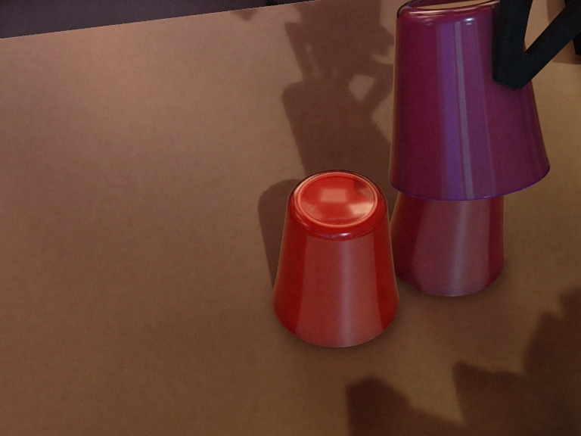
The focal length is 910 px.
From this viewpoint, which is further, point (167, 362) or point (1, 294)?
point (1, 294)

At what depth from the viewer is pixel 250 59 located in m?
0.73

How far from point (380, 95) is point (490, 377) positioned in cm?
26.5

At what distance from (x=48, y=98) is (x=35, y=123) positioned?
0.03 meters

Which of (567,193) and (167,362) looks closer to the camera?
(167,362)

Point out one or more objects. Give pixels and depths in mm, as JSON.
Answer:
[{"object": "red cup", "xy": [330, 262], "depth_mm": 487}]

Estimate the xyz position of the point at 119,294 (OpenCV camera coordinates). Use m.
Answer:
(-0.105, 0.047, 0.558)

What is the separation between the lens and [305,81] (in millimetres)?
712

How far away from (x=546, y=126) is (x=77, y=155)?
0.34 m

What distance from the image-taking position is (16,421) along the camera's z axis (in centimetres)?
49.5

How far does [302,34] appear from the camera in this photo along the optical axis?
75.9 cm

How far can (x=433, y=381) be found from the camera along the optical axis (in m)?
0.51

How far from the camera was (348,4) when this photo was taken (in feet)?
2.59

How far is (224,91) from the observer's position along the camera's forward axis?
70.5 cm

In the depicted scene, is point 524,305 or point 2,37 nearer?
point 524,305

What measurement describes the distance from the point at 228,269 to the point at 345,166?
0.12 meters

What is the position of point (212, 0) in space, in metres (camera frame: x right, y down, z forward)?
(-0.091, -0.255, 1.066)

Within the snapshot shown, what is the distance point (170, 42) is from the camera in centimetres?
75.5
